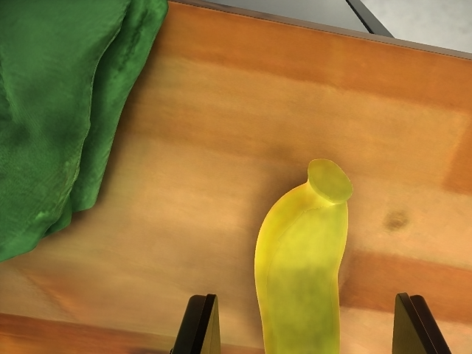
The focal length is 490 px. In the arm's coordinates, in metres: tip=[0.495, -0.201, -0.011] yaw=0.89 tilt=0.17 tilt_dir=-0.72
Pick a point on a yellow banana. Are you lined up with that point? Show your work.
Yellow banana: pixel (293, 228)
Going straight down, the gripper lands at: (303, 277)
Gap right in the image ≈ -0.004 m
Gap up in the image ≈ 0.017 m
Image right, in the arm's axes = (cos(yaw), sin(yaw)) = (cos(0.89), sin(0.89)) = (0.629, 0.777)
Image up, in the arm's axes = (-sin(yaw), cos(yaw)) = (-0.777, 0.629)
Move = gap right * image right + gap up * image up = -0.004 * (0.629, 0.777) + 0.017 * (-0.777, 0.629) = (-0.016, 0.008) m
New position = tip + move = (0.495, -0.201) + (-0.016, 0.008) = (0.479, -0.193) m
Length of the move = sqrt((-0.016)^2 + 0.008^2) = 0.018 m
Lined up (within 0.02 m)? 0.018 < 0.02, so yes
